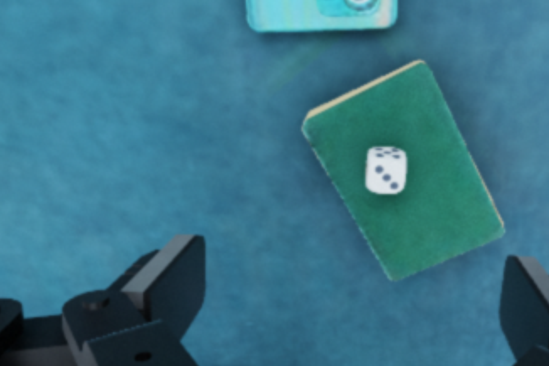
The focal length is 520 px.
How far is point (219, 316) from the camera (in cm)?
32.2
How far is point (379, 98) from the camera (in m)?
0.239
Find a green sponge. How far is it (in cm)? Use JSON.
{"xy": [423, 220], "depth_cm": 26.4}
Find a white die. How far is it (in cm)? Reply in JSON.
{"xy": [378, 176], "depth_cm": 23.5}
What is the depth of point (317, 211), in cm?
29.4
